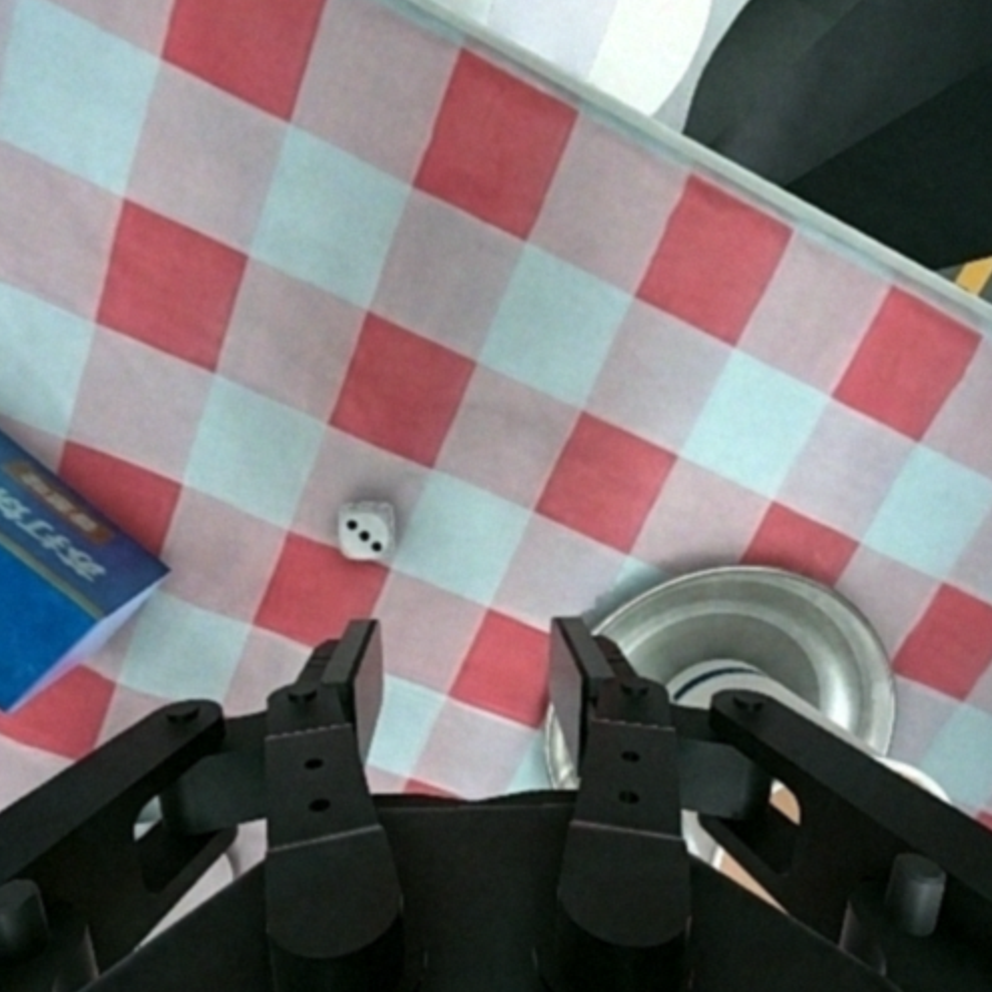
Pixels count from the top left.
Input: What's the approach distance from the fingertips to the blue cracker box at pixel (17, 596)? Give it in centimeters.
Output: About 4.1 cm
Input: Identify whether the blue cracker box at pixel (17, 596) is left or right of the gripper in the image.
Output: Left
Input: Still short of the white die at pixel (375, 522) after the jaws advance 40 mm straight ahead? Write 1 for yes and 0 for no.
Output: 1
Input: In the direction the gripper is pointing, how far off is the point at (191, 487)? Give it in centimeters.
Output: About 9.0 cm
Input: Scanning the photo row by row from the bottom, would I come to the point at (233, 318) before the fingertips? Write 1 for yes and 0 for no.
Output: 0
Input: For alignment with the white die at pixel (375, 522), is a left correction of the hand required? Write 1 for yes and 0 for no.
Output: 1
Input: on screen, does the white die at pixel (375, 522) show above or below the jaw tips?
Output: Above
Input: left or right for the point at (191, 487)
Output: Left
